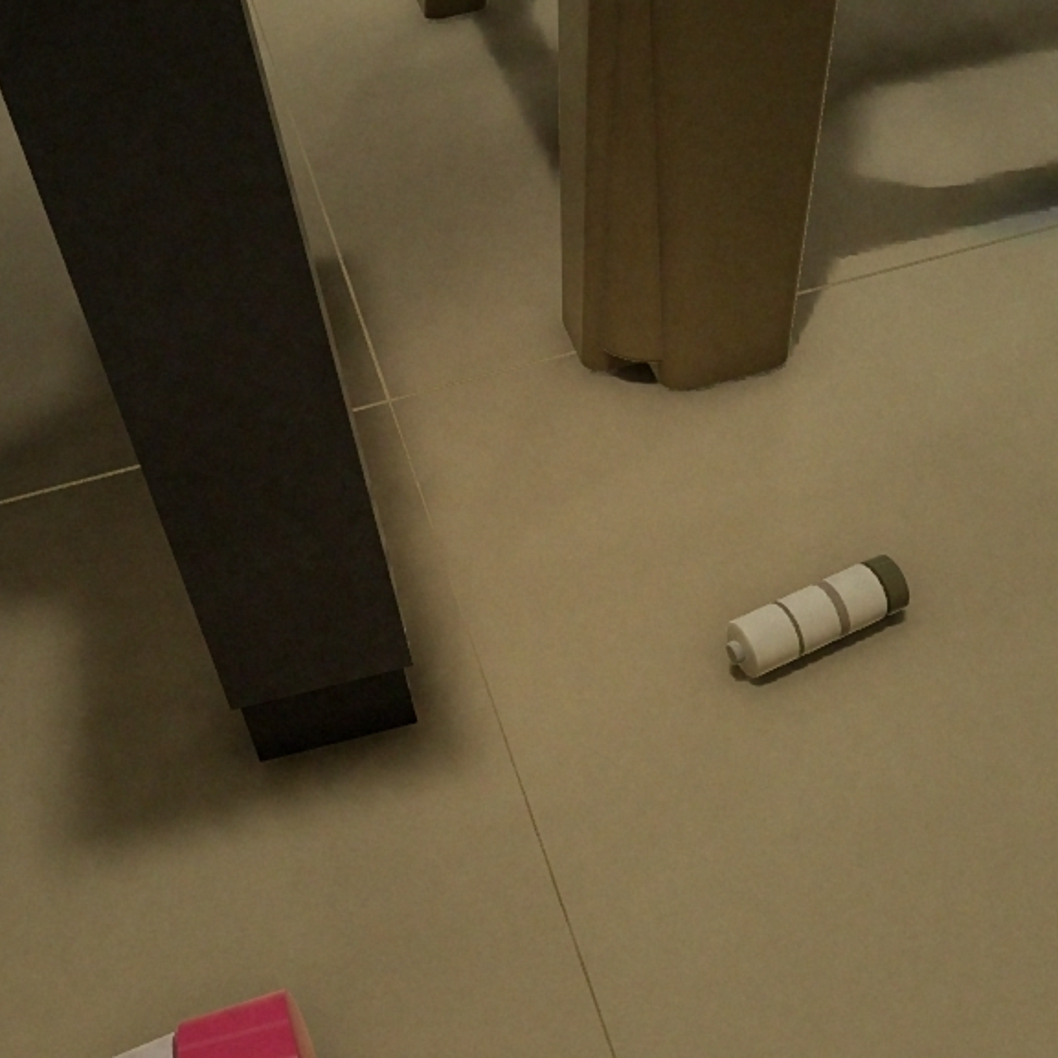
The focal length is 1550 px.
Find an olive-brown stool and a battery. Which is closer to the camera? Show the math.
Olive-brown stool: pixel (702, 116), depth ≈ 41.5 cm
Battery: pixel (831, 605), depth ≈ 35.5 cm
Compare the depths: 35.5 < 41.5
Closer to the camera: battery
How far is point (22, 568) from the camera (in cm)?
43.2
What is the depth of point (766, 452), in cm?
42.5
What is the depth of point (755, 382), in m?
0.45
